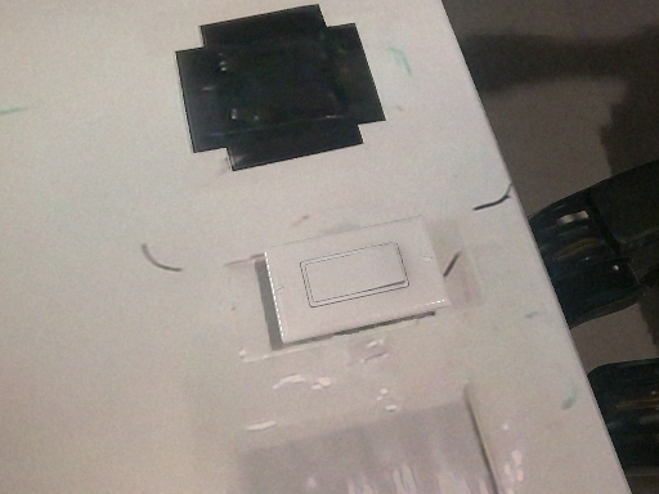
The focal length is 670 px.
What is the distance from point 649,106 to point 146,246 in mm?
1298

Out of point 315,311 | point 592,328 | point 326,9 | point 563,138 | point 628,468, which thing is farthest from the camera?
point 563,138

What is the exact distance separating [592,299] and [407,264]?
0.342 m

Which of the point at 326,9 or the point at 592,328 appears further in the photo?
the point at 592,328

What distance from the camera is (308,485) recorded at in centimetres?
40.5

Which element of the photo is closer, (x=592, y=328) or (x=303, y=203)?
(x=303, y=203)

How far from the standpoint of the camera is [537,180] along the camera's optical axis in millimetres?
1361

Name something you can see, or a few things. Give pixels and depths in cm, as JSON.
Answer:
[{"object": "white switch rocker", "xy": [362, 264], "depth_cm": 43.2}]

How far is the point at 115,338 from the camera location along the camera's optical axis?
0.445 m

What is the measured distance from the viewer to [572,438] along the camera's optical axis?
41.5 centimetres

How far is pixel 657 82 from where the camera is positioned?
4.791 ft

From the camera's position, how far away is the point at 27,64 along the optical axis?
0.542 m

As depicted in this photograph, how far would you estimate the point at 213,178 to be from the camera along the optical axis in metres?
0.496

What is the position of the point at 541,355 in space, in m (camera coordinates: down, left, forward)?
(0.071, -0.139, 0.437)

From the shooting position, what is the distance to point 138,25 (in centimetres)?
55.8

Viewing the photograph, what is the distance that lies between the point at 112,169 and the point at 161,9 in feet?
0.519

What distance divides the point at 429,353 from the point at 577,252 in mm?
335

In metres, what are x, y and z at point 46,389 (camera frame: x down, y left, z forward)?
(0.092, 0.183, 0.431)
